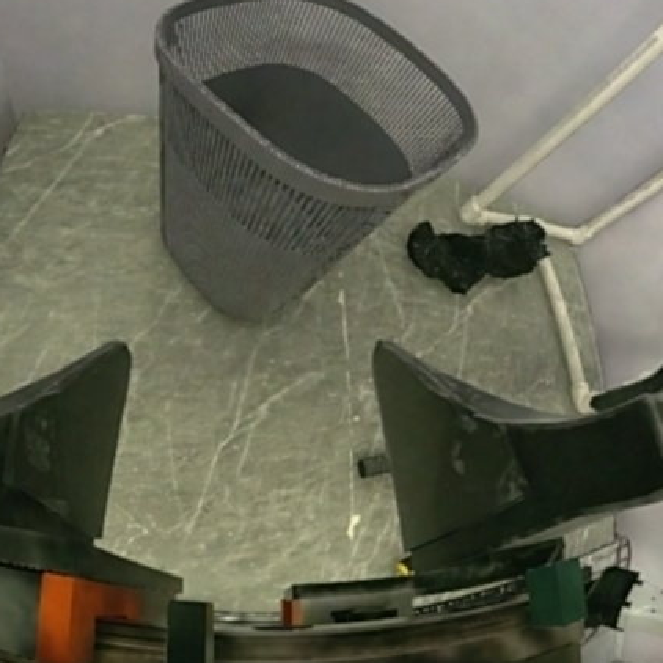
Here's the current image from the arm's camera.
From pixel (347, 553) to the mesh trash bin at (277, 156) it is 442 mm.
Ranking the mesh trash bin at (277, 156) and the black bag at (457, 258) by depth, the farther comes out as the black bag.
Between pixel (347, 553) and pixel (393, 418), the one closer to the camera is pixel (393, 418).
